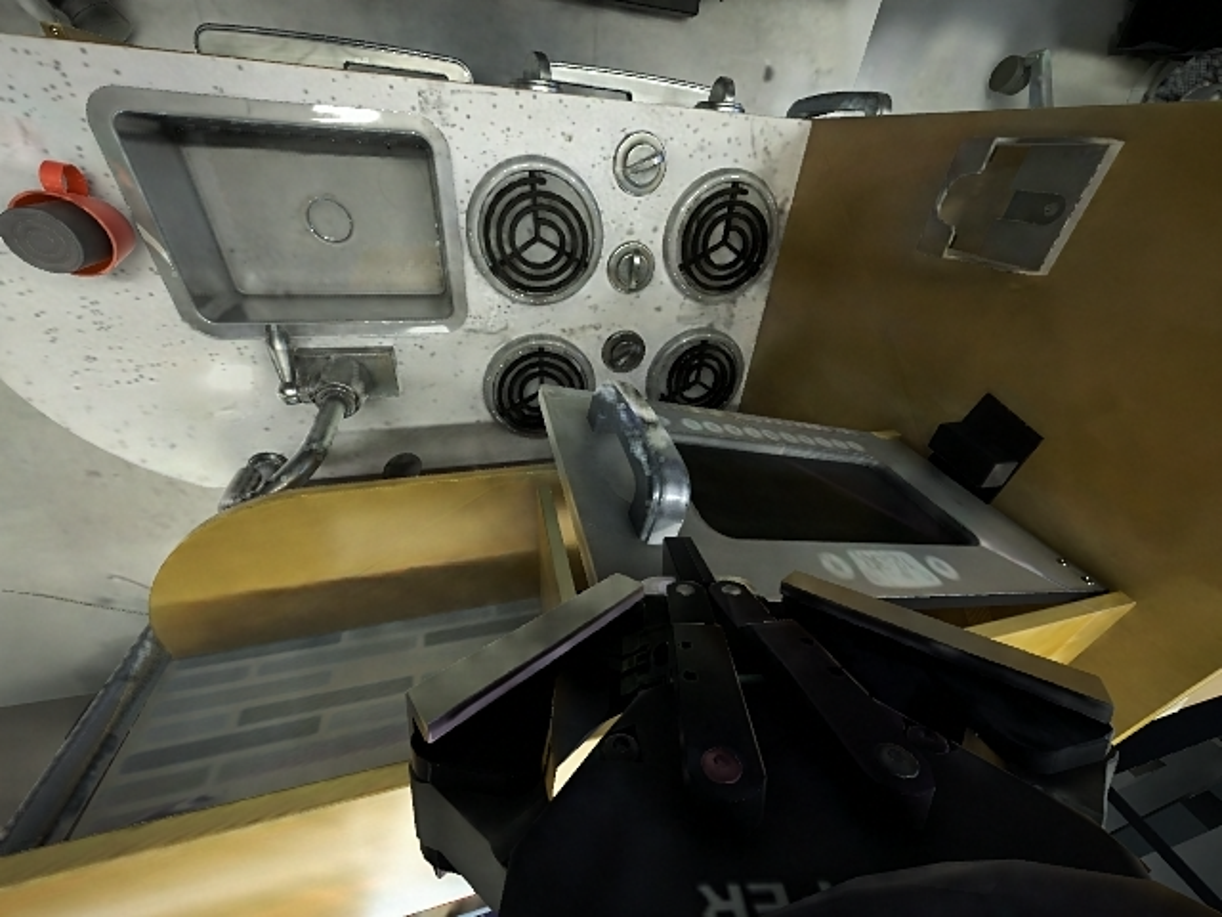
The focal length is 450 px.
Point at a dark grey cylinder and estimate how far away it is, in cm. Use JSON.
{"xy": [75, 247], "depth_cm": 32.3}
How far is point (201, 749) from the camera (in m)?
0.280
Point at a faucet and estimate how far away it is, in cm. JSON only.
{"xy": [306, 459], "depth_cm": 34.4}
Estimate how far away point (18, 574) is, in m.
1.089
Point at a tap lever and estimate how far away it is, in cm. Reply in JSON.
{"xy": [275, 344], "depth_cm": 41.6}
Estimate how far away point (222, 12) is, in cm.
67.9
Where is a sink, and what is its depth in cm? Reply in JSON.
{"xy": [291, 245], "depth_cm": 46.1}
